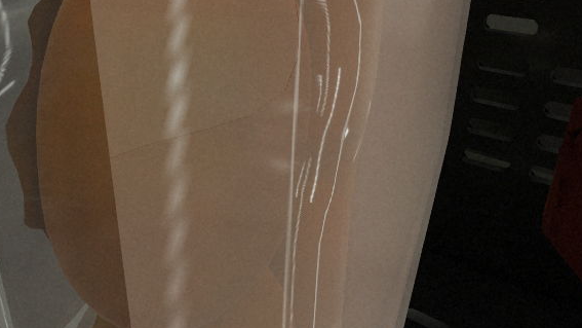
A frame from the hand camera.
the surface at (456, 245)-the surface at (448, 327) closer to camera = surface at (448, 327)
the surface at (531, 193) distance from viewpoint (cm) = 29.1
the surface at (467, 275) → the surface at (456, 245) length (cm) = 1.7
